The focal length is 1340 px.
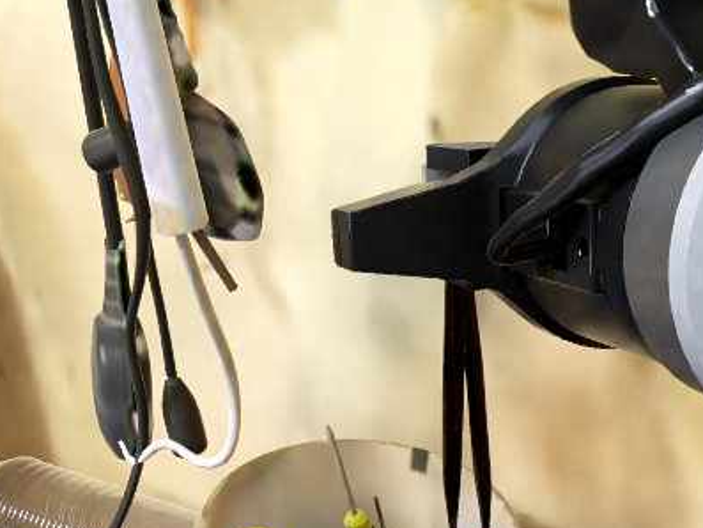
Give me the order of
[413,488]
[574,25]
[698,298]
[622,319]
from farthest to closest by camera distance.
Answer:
1. [413,488]
2. [574,25]
3. [622,319]
4. [698,298]

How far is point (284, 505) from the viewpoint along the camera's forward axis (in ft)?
1.846

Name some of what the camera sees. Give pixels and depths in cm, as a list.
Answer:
- tweezers [463, 346]: 47.3 cm

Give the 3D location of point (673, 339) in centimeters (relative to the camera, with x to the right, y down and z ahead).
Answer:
(6.8, 1.6, 28.7)

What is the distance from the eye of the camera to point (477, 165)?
357 millimetres

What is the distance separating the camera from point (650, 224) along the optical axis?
0.940 ft

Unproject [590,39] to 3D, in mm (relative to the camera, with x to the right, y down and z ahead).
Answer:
(60, -56, 342)

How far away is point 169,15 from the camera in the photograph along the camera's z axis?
41.3 centimetres

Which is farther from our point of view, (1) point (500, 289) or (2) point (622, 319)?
(1) point (500, 289)

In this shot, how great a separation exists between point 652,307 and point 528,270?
0.178 feet

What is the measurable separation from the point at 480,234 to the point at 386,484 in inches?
9.33

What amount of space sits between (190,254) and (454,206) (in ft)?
0.343

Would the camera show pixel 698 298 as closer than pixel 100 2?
Yes

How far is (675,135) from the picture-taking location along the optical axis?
0.957 ft

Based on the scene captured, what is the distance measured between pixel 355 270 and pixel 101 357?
179mm

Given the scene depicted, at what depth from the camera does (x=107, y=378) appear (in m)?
0.498

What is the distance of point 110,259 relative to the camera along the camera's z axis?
484 mm

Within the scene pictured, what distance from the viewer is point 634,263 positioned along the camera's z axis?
0.292 meters
